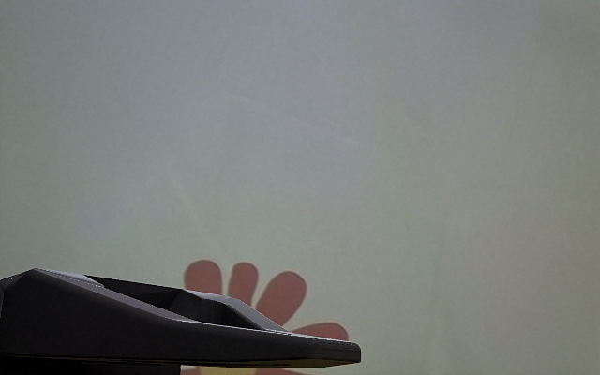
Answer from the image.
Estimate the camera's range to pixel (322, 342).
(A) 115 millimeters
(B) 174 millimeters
A
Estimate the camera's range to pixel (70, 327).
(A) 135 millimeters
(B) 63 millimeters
A
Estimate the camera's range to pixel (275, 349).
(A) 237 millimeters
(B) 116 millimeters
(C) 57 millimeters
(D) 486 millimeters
B
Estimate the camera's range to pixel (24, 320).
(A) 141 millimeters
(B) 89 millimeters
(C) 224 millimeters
A
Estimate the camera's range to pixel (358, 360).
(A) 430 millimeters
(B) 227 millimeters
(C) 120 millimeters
C
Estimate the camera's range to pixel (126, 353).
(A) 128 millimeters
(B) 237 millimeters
A
